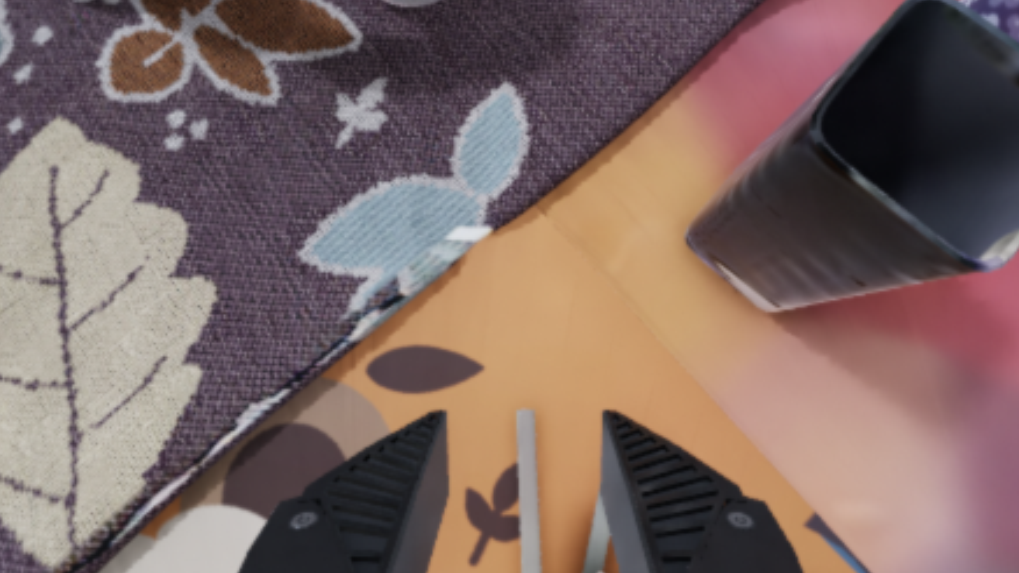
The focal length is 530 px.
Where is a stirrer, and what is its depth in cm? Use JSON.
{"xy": [531, 532], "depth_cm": 23.1}
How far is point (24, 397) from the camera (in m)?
0.24
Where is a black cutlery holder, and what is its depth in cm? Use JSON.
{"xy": [948, 124], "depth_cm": 18.5}
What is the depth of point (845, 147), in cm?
22.5
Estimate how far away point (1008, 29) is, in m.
0.21
